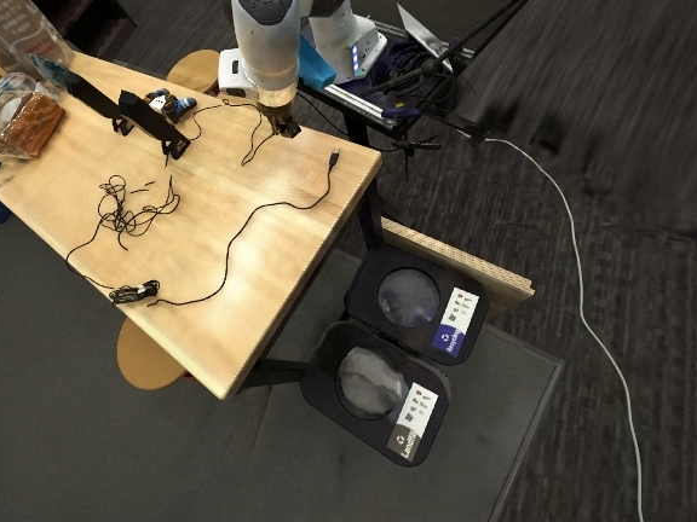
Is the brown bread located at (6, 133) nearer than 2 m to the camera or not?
yes
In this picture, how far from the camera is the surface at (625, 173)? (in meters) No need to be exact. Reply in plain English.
The depth is 1.5 m.
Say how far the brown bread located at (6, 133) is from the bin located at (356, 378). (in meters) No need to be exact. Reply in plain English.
That's roughly 1.3 m.
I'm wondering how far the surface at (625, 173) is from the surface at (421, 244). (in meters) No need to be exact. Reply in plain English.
Around 1.3 m, point to point.
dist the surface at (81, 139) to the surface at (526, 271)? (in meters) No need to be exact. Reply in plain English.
About 1.8 m, straight-line.
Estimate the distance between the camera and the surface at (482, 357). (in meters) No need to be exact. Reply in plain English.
1.4 m or so.
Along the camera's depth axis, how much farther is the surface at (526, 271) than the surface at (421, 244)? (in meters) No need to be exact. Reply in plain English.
The surface at (526, 271) sits 0.5 m further back.
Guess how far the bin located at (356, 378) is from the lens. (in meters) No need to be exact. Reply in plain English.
Estimated at 0.9 m.
